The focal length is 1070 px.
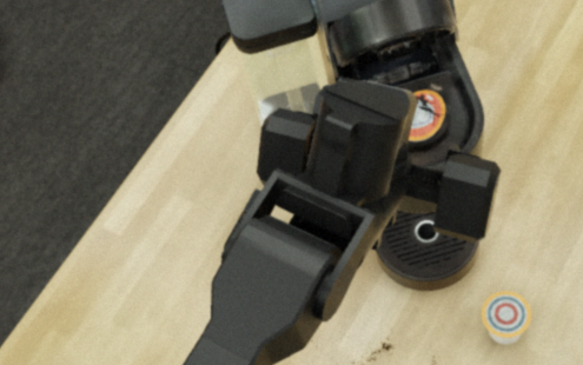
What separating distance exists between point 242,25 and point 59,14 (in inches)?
56.83

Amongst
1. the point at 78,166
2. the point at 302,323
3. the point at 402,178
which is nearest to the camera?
the point at 302,323

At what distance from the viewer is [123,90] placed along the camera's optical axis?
2237 millimetres

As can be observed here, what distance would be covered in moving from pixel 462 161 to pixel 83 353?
58.1cm

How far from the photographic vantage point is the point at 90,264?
4.125 ft

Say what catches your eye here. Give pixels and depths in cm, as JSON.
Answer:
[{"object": "drip tray", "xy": [469, 263], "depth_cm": 116.2}]

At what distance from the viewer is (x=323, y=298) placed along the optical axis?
0.663m

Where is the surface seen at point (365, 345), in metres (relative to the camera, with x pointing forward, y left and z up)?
(1.162, -0.080, -0.175)

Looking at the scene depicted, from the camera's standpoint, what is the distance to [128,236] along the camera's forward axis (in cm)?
126.7

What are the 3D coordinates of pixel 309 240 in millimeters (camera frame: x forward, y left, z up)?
(676, -11, -36)

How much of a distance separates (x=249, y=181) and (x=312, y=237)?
60.0cm

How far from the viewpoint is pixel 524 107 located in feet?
4.167

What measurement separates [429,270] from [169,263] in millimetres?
301

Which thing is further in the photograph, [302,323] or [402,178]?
[402,178]

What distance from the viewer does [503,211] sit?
47.70 inches

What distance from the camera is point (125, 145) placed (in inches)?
85.50

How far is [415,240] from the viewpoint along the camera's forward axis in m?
1.176
